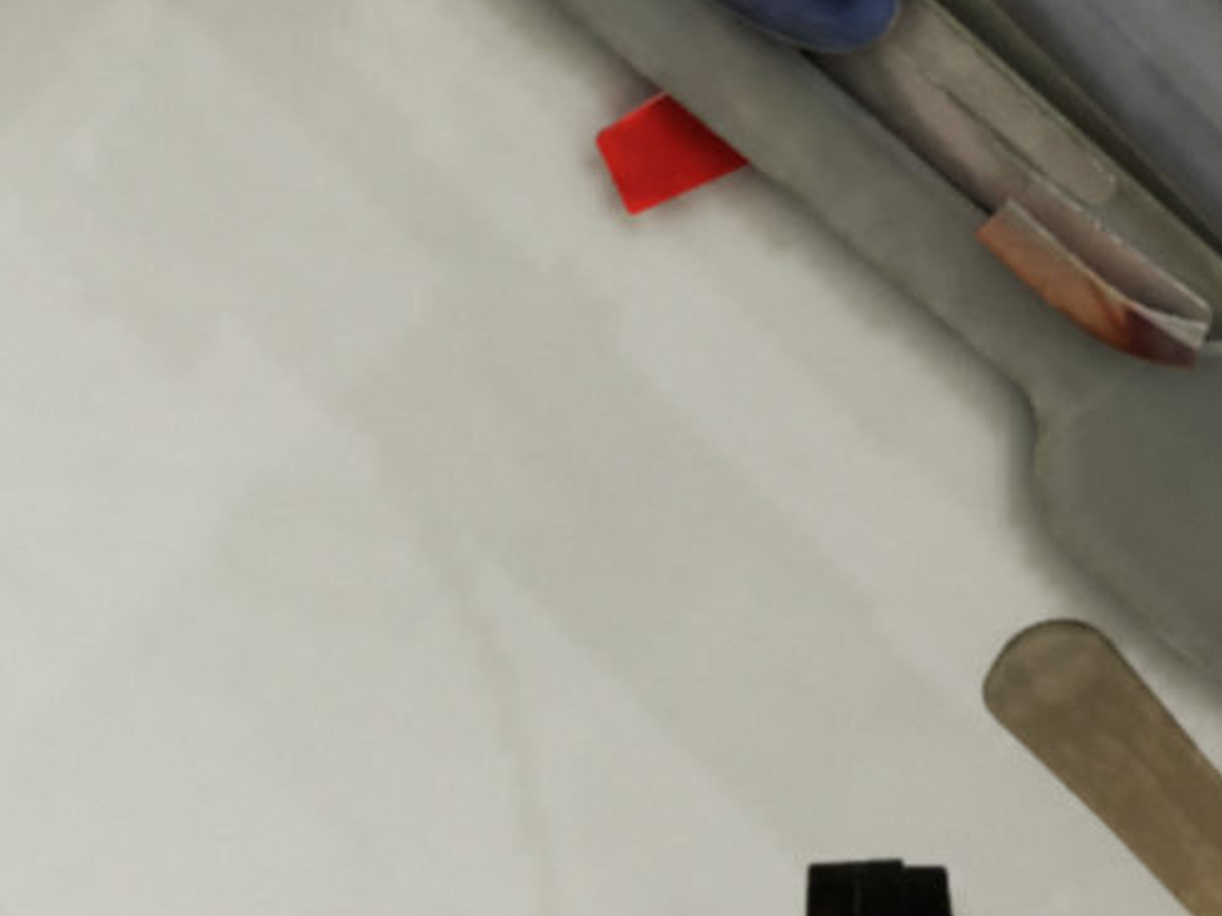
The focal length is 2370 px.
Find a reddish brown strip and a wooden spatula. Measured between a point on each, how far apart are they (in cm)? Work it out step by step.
Reddish brown strip: pixel (1041, 265), depth ≈ 40.0 cm
Wooden spatula: pixel (1101, 710), depth ≈ 46.1 cm
Gap across the image ≈ 7.9 cm
Depth gap = 46.1 − 40.0 = 6.1 cm
Straight-line distance = √(gap across the image² + depth gap²) = √(7.9² + 6.1²) = 10.0 cm
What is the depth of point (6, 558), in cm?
44.7
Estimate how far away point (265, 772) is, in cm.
46.9
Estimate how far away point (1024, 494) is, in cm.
44.0
